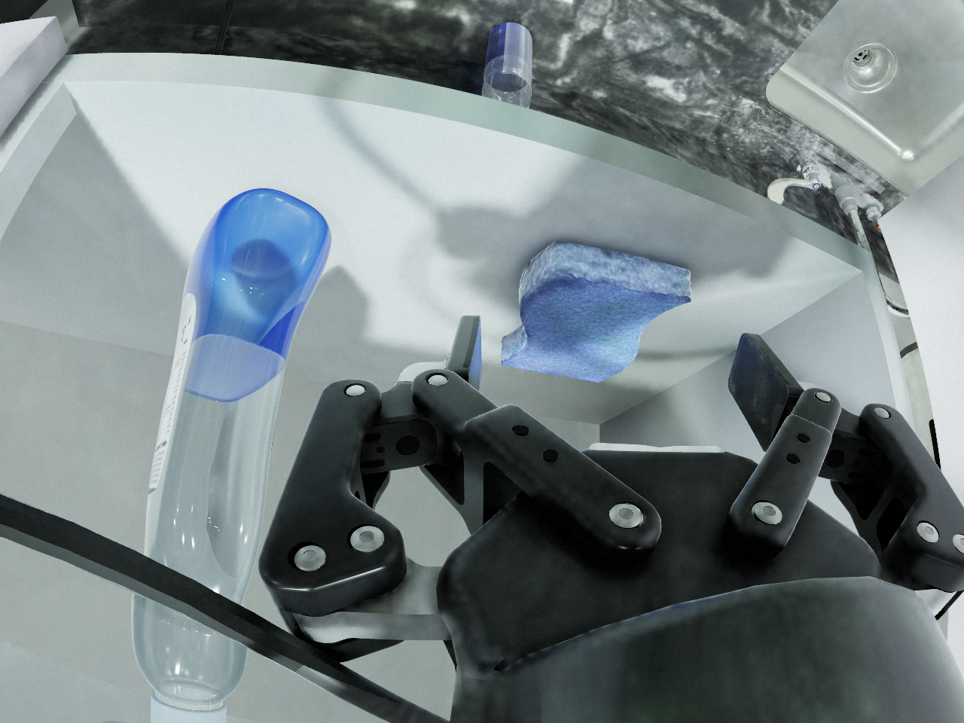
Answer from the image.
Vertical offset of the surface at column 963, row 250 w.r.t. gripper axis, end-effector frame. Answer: About 4.7 centimetres up.
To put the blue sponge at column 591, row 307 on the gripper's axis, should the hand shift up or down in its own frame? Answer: It's down.
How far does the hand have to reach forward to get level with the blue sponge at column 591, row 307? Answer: 5.7 centimetres or so.
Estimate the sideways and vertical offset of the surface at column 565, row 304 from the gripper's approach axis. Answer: You'd move 1.0 centimetres to the left and 1.5 centimetres down.
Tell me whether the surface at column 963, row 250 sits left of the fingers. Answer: Nope.
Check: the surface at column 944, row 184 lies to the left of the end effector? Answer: Nope.
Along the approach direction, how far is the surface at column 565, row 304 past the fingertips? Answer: 5.8 centimetres more.
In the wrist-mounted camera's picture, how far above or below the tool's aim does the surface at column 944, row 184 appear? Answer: Looks like 7.1 centimetres up.
